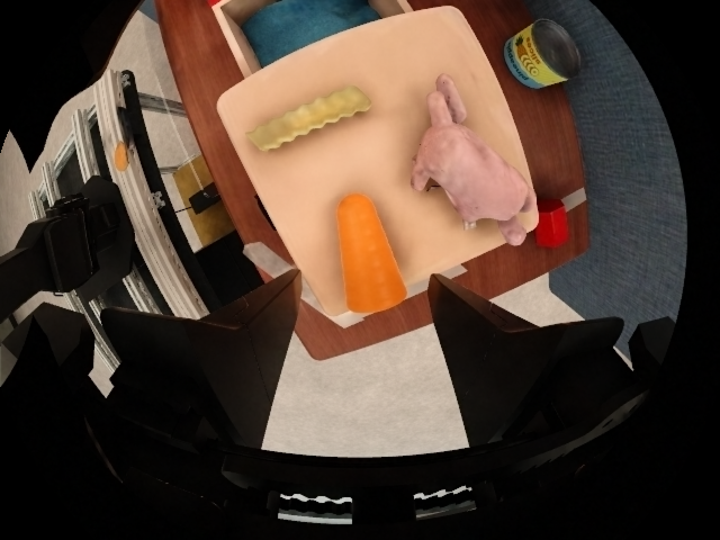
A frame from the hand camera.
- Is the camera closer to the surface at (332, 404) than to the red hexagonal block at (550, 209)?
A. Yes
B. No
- B.
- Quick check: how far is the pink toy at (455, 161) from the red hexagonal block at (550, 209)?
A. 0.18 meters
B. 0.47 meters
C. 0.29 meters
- A.
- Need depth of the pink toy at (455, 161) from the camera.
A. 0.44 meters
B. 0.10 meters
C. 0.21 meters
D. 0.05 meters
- B.
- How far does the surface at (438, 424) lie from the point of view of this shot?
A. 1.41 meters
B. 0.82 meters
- A.
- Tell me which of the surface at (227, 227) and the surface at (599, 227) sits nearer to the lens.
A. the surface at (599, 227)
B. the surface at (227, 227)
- A.
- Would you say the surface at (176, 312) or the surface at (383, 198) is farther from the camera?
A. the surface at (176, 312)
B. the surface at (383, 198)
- A.
